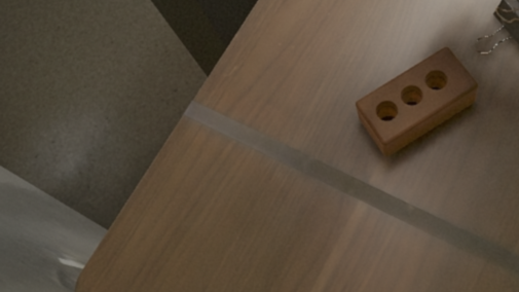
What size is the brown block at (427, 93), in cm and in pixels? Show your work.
True size ≈ 11.3 cm
Opposite edges: (368, 131), (466, 69)
Size in pixels = √((466 − 368)² + (131 − 69)²) = 116 px
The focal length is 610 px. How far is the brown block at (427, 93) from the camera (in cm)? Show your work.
Depth = focal length × true size ÷ size in pixels = 610 × 11.3 ÷ 116 = 59.4 cm
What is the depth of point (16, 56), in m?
1.80
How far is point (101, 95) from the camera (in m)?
1.71
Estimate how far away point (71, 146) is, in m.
1.65
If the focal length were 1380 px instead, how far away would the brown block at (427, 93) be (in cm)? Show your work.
Depth = focal length × true size ÷ size in pixels = 1380 × 11.3 ÷ 116 = 134.4 cm
